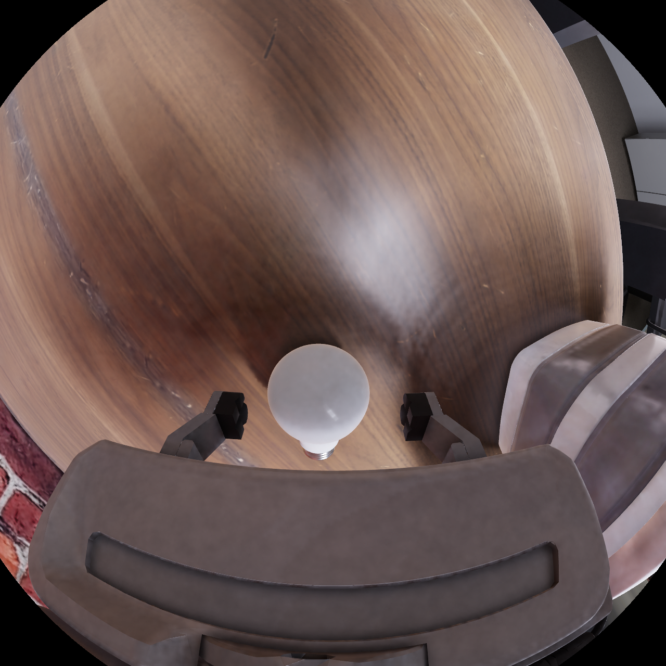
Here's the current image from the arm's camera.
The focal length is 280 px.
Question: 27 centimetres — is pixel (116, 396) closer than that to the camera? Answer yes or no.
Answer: Yes

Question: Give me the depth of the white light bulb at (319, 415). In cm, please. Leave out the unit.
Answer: 13.1

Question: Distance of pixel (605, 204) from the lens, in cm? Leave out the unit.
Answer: 16.1

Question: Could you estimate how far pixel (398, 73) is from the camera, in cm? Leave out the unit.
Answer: 11.6

